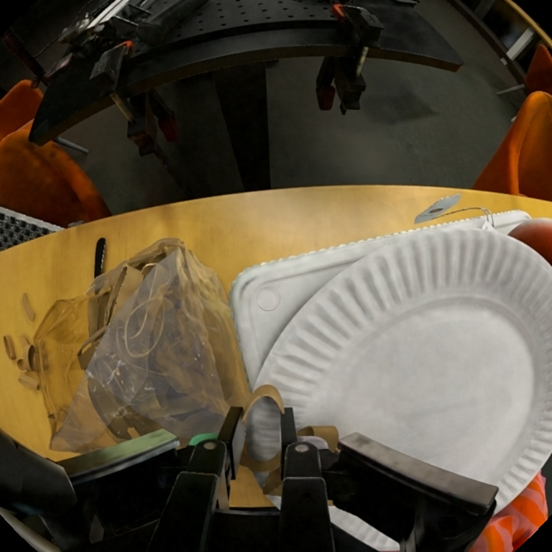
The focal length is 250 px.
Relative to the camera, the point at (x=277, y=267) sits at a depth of 13.2 centimeters.
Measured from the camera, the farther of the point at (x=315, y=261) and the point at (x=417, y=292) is the point at (x=315, y=261).
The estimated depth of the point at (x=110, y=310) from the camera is 15.2 centimeters.
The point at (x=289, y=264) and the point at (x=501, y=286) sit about 12.0 centimeters from each other.
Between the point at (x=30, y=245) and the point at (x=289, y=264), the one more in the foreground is the point at (x=289, y=264).
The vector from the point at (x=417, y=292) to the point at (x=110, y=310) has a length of 19.4 centimeters.
